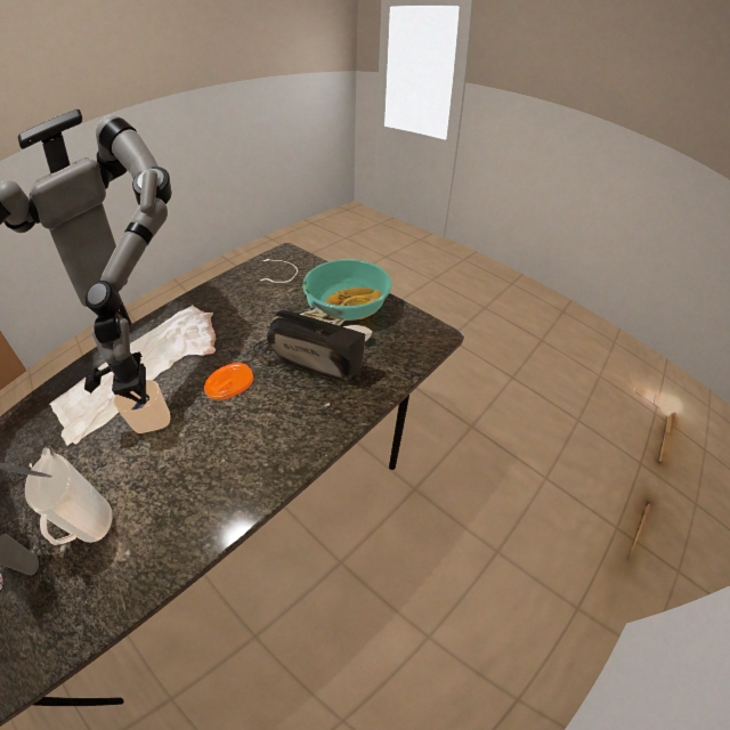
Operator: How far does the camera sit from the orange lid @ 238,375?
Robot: ~923mm.
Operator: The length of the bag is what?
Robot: ~243mm.
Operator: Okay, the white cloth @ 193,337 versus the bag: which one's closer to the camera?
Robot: The bag.
